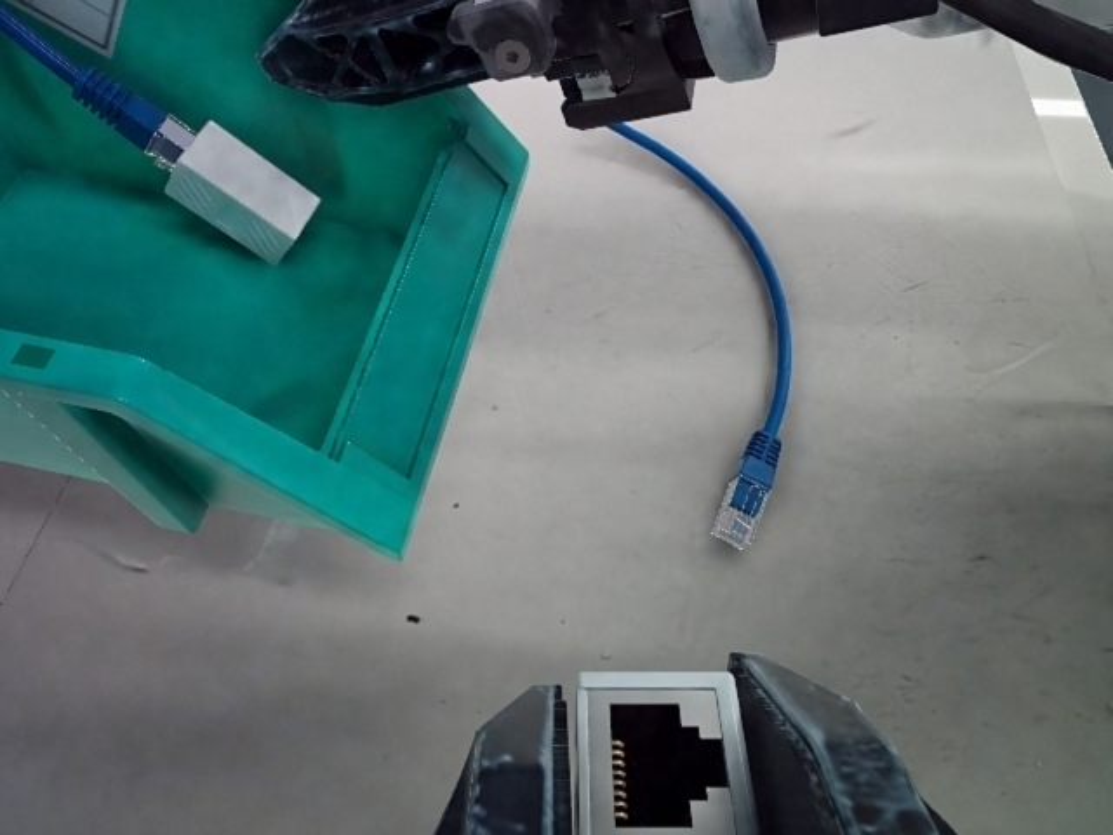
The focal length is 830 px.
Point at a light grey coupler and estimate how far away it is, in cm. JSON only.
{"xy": [253, 197], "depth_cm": 22.4}
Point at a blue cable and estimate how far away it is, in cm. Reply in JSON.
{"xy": [167, 140], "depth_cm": 21.8}
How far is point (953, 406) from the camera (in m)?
0.298
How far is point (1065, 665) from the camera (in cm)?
24.3
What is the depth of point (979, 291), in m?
0.330
